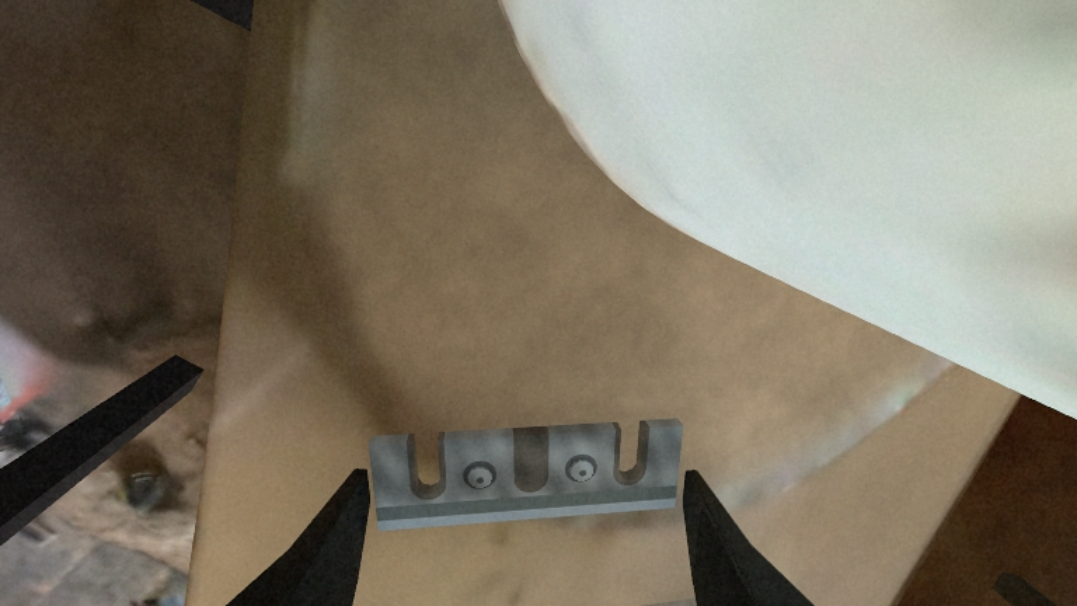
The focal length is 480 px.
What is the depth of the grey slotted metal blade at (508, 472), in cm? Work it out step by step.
True size ~ 8.5 cm
Edge pixels: (373, 483), (680, 460)
Apparent size = sqrt((680 - 373)**2 + (483 - 460)**2) = 308 px
Distance = focal length * true size / apparent size = 480 * 8.5 / 308 = 13.2 cm
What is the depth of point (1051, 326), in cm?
2.7
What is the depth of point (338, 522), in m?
0.11
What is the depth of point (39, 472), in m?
0.56
